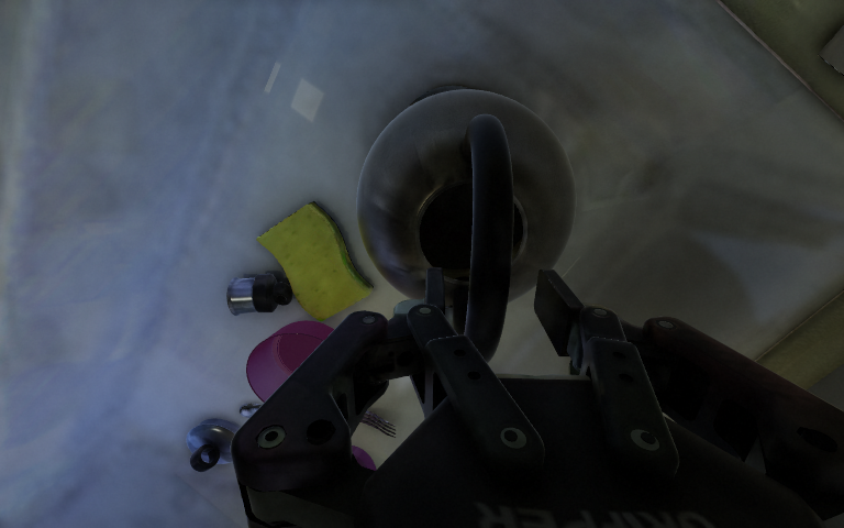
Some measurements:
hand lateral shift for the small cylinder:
20.1cm left.
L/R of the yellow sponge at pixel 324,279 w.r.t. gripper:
Left.
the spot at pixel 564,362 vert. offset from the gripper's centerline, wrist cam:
16.3cm down.
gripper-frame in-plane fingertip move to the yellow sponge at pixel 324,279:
13.7cm left, then 9.0cm down.
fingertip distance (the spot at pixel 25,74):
26.1cm.
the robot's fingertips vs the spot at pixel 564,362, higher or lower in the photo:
Higher.
